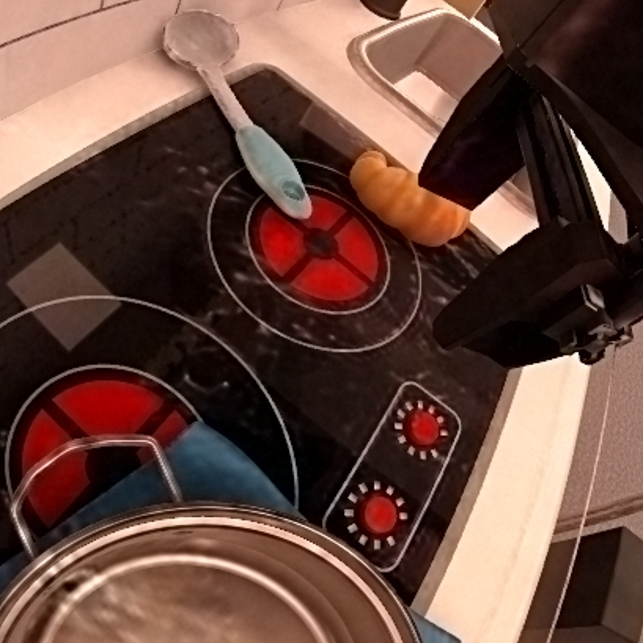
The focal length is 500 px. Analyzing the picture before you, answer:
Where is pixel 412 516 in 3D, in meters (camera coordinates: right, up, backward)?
(0.029, -0.065, -0.155)

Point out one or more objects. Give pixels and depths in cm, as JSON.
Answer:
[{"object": "spoon", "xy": [208, 52], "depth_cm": 22.3}, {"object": "orange croissant", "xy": [370, 173], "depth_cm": 20.6}]

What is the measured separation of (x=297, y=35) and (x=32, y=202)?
0.203 metres

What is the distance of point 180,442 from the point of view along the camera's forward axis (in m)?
0.130

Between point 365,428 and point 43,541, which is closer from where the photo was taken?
point 43,541

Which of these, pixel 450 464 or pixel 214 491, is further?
pixel 450 464

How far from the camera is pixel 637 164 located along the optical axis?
78mm

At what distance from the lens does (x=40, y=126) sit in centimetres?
16.6

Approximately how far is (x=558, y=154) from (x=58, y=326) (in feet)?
0.471

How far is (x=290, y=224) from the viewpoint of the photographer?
0.629ft

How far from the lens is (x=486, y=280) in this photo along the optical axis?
0.105 metres

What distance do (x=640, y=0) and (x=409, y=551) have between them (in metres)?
0.158

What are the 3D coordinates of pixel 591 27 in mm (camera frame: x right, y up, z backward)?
(46, 49, -65)

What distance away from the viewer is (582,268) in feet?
0.258

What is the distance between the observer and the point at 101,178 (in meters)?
0.164

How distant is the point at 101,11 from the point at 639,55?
0.190m

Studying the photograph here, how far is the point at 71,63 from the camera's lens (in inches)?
6.72

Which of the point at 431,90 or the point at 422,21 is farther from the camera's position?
the point at 431,90
